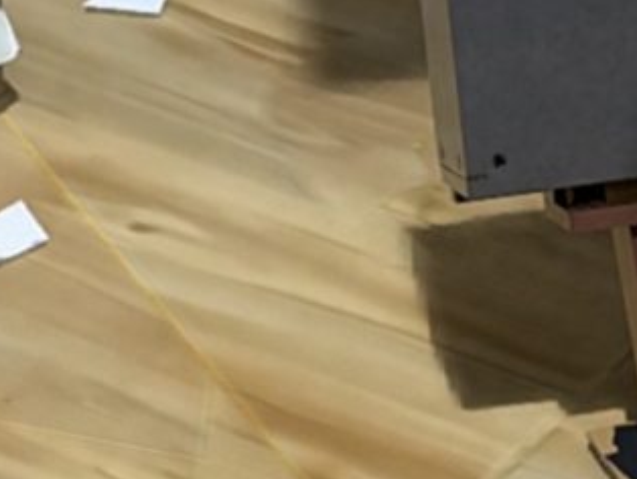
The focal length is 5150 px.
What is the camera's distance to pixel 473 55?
148.7 cm

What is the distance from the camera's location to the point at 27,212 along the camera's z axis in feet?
5.51

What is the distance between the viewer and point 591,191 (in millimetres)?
1518

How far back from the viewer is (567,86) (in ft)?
4.90

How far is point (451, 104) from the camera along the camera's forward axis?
1.50 meters

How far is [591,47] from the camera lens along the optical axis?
58.78 inches

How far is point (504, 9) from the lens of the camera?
1.49 meters

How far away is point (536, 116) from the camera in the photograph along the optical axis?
1.49 m

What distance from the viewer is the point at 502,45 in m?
1.49
